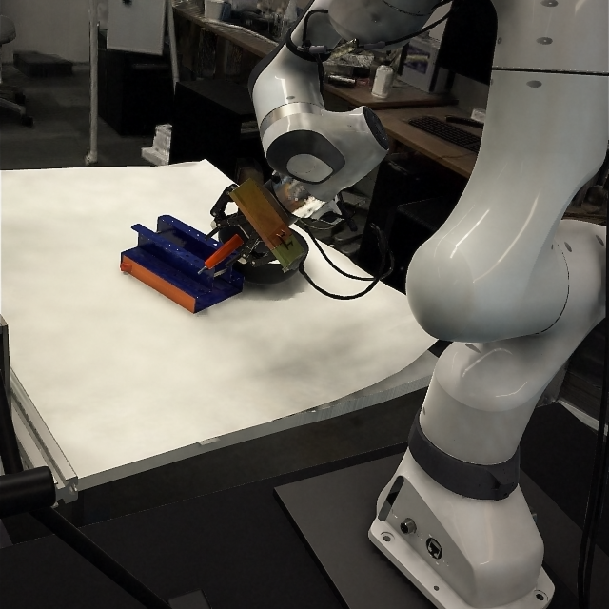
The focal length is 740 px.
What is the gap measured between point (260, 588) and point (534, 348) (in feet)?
1.263

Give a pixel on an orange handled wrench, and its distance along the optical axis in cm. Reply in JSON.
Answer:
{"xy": [221, 253], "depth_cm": 121.9}

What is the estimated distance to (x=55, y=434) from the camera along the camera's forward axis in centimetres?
96.6

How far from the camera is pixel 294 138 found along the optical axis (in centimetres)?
96.0

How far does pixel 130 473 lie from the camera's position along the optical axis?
0.960 metres

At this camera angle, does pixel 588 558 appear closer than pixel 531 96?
No

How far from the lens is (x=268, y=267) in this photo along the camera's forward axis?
1.316 metres

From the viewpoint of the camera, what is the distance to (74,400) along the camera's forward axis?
102.7 centimetres

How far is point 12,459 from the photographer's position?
57.2 centimetres

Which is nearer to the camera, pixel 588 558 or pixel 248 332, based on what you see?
pixel 588 558

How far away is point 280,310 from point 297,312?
0.030m

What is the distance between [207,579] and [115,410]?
311mm

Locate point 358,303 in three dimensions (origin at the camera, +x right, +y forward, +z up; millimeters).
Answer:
(97, 1336, 3)

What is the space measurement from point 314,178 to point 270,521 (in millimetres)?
455

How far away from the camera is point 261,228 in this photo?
3.483 ft

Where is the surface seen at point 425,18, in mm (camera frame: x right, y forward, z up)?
(133, 815, 314)

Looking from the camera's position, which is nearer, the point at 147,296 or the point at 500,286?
the point at 500,286

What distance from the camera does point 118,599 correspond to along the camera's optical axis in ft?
2.493
